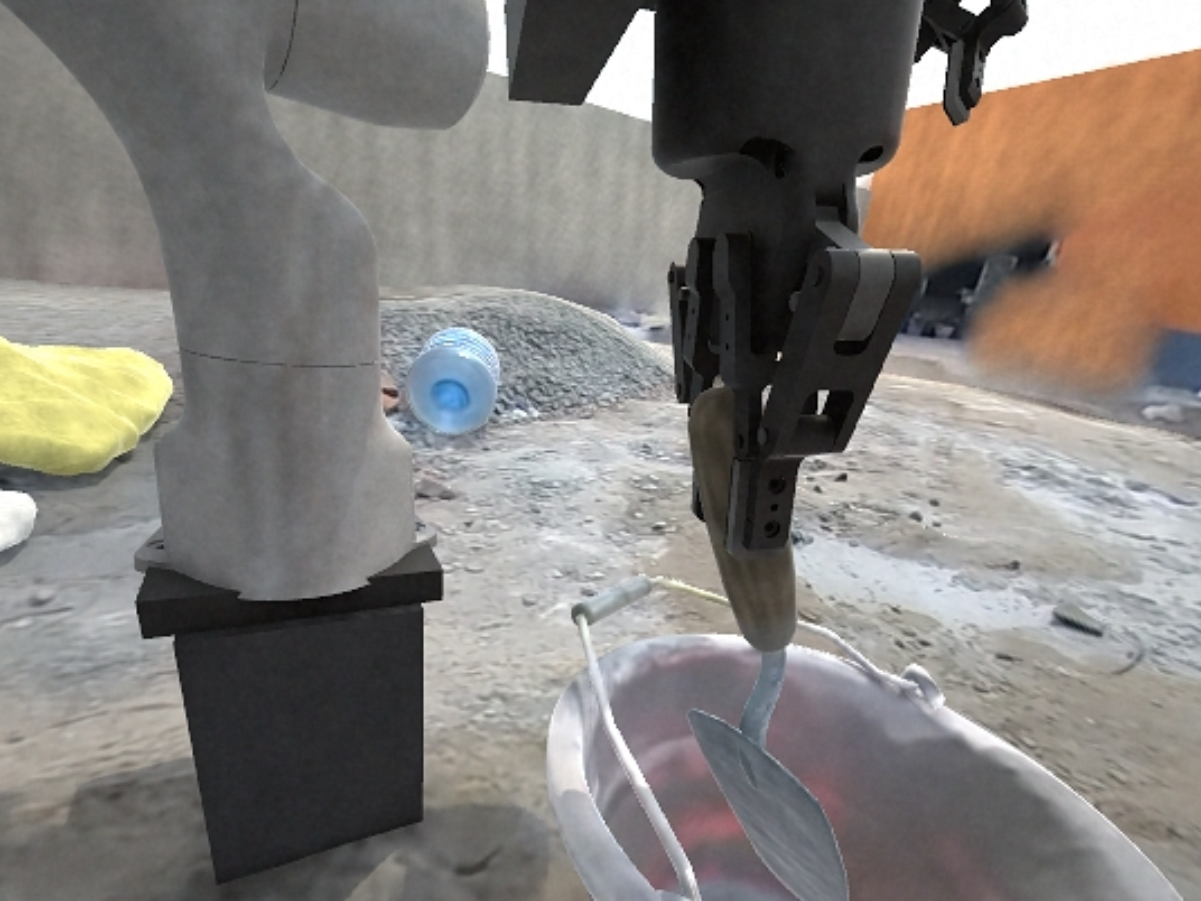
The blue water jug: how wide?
Around 268 mm.

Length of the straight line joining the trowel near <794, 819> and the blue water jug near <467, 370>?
Around 1673 mm.

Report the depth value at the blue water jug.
Around 1731 mm.

